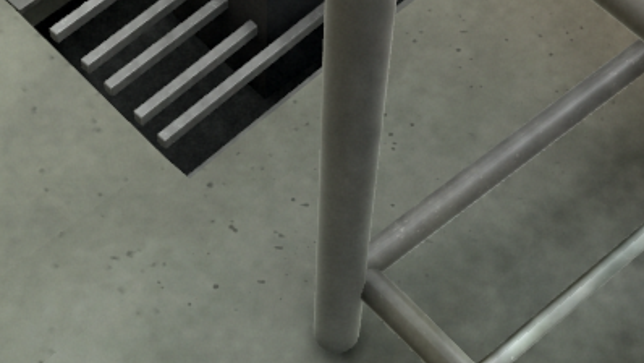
Find the distance between the floor drain grate located at (194, 117) and the steel drying rack located at (360, 47).
=> 50.9 cm
Is the floor drain grate located at (194, 117) more than 200 cm from where the picture was taken?
=> No
Tell me the distance between the camera and the steel drying rack located at (360, 47).
=> 65.9 cm
Estimate how far from the lens point (353, 101) is.
=> 70.2 cm
distance camera point (334, 120)
=> 72.5 cm
How do point (75, 13) and point (356, 80) compare, which is closer to the camera?
=> Point (356, 80)
Checking: how far is point (478, 182) from my camera right now?
=> 97.7 cm
